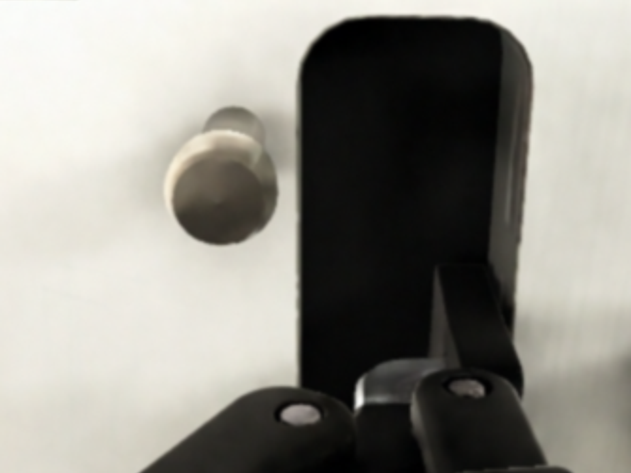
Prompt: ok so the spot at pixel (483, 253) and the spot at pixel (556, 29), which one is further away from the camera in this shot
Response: The spot at pixel (483, 253).

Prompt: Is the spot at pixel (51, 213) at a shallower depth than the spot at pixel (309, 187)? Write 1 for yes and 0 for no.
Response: 1

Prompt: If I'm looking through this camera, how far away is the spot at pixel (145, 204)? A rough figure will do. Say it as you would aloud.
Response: Six inches.

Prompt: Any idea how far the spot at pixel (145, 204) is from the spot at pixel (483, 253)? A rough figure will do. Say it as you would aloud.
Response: Two inches.

